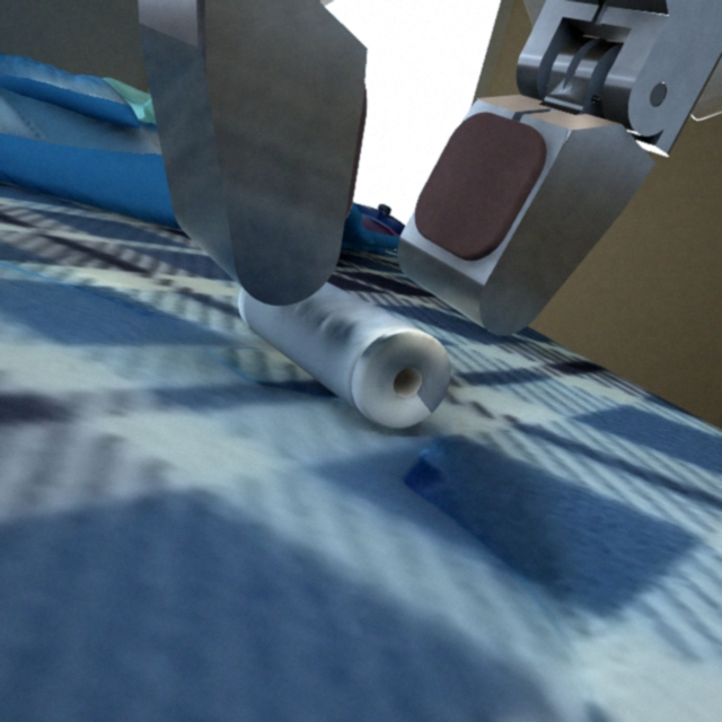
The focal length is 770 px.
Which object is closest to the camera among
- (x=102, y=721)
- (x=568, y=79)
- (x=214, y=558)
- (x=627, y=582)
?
(x=102, y=721)

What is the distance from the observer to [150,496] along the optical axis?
3.81 inches

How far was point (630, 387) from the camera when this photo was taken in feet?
0.921

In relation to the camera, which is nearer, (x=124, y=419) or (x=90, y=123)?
(x=124, y=419)

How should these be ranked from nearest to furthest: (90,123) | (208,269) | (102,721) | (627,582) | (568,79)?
(102,721) → (627,582) → (568,79) → (208,269) → (90,123)

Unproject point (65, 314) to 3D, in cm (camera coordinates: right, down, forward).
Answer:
(-6.6, -1.0, 17.3)

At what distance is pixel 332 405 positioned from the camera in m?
0.157

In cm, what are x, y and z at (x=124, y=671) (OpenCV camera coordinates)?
(-2.0, 2.6, 6.4)

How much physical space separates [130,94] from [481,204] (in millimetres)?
418

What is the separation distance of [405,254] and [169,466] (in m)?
0.098

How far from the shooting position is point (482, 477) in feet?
0.452

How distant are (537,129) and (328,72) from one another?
5.9 centimetres

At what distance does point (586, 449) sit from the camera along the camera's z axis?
177 mm

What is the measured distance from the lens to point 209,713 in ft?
0.204

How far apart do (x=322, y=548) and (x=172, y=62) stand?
0.273 feet

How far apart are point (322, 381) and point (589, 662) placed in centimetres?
8.5

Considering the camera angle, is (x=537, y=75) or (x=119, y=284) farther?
(x=119, y=284)

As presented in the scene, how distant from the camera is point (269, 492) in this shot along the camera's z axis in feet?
0.353

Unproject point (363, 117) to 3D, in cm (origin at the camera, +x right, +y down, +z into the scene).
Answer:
(0.0, -4.2, 13.3)

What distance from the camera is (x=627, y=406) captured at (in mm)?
242

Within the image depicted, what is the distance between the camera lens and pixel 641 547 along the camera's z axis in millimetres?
125

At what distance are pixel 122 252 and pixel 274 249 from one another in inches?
6.34

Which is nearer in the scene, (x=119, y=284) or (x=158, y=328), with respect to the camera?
(x=158, y=328)
